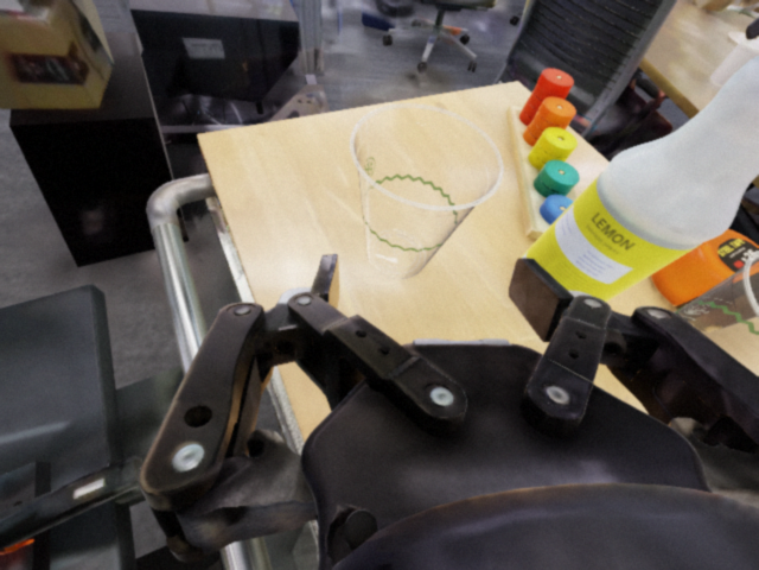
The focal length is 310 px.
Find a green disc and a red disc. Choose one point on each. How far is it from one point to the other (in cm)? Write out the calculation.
Green disc: pixel (559, 182), depth: about 31.0 cm
Red disc: pixel (556, 87), depth: about 34.6 cm
Gap in the image plane: about 11.9 cm
Depth gap = 34.6 - 31.0 = 3.6 cm
Total distance = sqrt(gap in the image plane^2 + depth gap^2) = sqrt(11.9^2 + 3.6^2) = 12.4 cm
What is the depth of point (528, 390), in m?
0.069
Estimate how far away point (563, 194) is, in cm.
31.9
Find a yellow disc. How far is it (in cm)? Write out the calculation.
Pixel: (552, 137)
Opposite edges: (543, 132), (572, 151)
Apparent size = sqrt((572 - 543)^2 + (151 - 132)^2) = 35 px
Physical size: about 3.6 cm
Distance from the camera = focal length * physical size / apparent size = 310 * 3.6 / 35 = 31.9 cm
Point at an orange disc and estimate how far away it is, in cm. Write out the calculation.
Pixel: (557, 115)
Opposite edges: (542, 102), (571, 119)
Apparent size = sqrt((571 - 542)^2 + (119 - 102)^2) = 34 px
Physical size: about 3.7 cm
Distance from the camera = focal length * physical size / apparent size = 310 * 3.7 / 34 = 33.7 cm
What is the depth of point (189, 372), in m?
0.074
